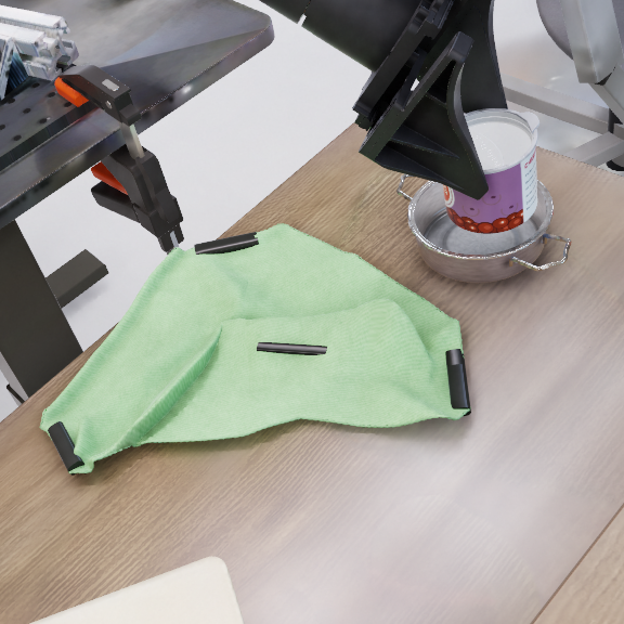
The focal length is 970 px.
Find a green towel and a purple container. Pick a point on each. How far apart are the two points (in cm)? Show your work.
Green towel: at (250, 323), depth ~ 67.5 cm
Purple container: at (510, 186), depth ~ 62.3 cm
Gap across the image ~ 18.9 cm
Depth gap = 67.5 - 62.3 = 5.2 cm
Straight-line distance = sqrt(gap across the image**2 + depth gap**2) = sqrt(18.9**2 + 5.2**2) = 19.6 cm
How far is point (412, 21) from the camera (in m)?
0.55
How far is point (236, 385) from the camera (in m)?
0.66
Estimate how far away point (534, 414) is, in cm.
59.5
